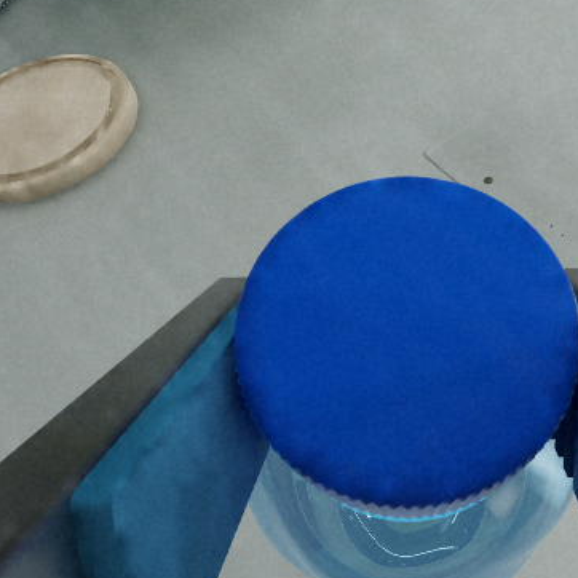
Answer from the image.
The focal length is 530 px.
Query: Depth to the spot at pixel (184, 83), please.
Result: The depth is 51 centimeters.
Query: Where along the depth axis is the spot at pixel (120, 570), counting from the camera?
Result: The depth is 4 centimeters.
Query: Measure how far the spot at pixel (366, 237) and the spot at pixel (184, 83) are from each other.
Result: I get 49 centimeters.
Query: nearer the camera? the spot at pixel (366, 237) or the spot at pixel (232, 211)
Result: The closer one is the spot at pixel (366, 237).
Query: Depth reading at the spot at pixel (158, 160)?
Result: Maybe 47 centimeters.
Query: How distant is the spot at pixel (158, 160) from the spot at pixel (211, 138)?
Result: My estimate is 5 centimeters.
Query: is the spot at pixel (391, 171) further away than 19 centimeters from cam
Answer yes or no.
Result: Yes.
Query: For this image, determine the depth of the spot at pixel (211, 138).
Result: 47 centimeters or so.
